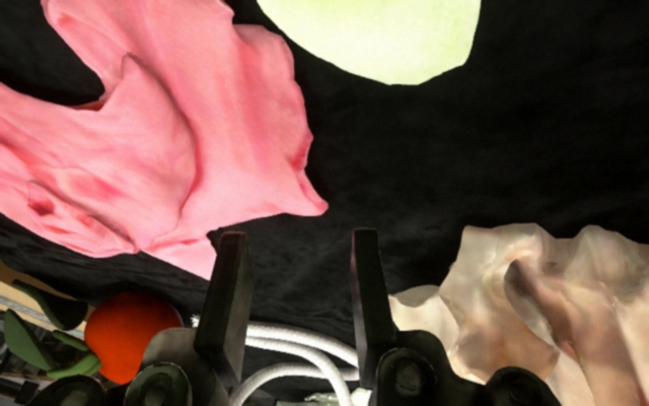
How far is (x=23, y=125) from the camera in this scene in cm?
18.2

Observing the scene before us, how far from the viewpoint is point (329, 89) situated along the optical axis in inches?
5.65

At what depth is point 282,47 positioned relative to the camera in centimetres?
13.0

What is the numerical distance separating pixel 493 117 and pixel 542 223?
6.7 cm

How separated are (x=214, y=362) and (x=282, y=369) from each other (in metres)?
0.346

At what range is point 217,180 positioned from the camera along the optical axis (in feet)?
0.634

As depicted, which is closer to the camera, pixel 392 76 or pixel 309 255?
pixel 392 76

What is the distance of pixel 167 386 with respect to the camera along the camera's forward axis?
0.079 meters

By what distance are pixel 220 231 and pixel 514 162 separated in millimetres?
161

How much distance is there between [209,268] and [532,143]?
20.8 centimetres

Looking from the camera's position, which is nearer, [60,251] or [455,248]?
[455,248]

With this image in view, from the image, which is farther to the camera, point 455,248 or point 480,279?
point 455,248

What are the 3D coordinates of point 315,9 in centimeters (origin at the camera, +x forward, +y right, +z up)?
(8.8, -0.2, 4.1)

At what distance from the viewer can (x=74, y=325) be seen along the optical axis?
34.7 centimetres

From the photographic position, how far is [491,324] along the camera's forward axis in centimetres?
16.8

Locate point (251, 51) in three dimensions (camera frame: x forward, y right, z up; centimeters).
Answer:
(13.3, -2.3, 4.9)

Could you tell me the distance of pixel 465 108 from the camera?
138 millimetres
